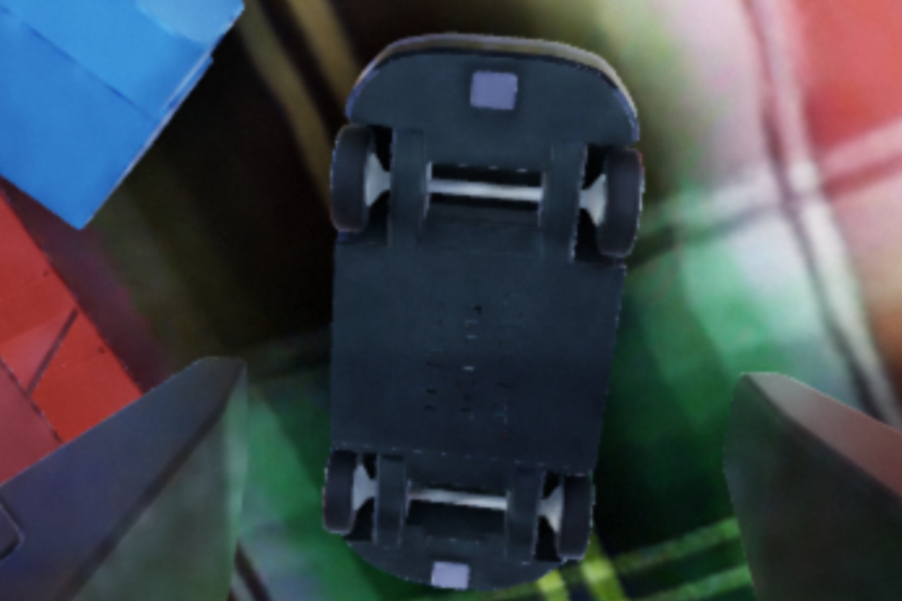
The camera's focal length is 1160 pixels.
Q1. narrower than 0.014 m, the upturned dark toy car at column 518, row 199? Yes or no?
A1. No.

